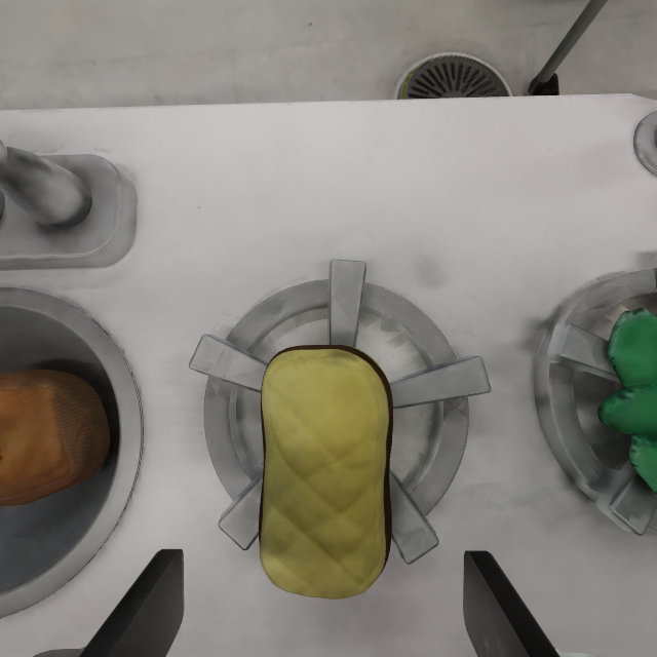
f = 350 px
Operator: Give me the depth of the yellow plushy at (304,508). Round it. Write numbers in words.
Robot: Four inches.
Operator: To get my fingers lined up with the point at (476,473), which way and how far do I move sideways? Round it. Write numbers in words.
Robot: Three inches to the right.
Operator: How far does the point at (192,401) sit to either side of the jaws? Round it. Write numbers in words.
Robot: Three inches to the left.
